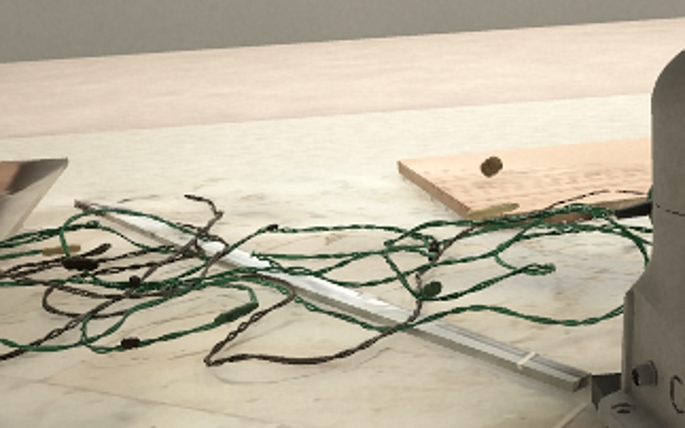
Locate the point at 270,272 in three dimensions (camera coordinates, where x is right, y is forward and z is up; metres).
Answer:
(-0.068, 1.189, -0.055)

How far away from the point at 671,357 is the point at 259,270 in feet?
1.723

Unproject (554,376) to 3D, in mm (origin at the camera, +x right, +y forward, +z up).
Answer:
(154, 903, -118)

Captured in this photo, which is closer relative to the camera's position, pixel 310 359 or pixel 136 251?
pixel 310 359

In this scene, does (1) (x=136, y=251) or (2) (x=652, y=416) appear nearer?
(2) (x=652, y=416)

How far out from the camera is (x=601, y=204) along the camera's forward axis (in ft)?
4.487

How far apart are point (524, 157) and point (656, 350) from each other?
0.882 meters

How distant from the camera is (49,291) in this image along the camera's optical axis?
1201 millimetres

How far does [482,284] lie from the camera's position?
3.308 ft

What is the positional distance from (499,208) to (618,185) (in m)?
0.228

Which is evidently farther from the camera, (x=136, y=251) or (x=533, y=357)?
(x=136, y=251)

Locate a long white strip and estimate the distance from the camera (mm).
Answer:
[569, 380], 893 mm

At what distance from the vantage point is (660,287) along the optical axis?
2.512 ft

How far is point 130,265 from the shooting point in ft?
4.154

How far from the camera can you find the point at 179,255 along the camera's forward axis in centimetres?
129.8

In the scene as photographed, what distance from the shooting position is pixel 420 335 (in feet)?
3.372

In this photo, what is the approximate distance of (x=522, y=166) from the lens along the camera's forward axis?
1.581 m

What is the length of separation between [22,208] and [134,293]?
0.302 meters
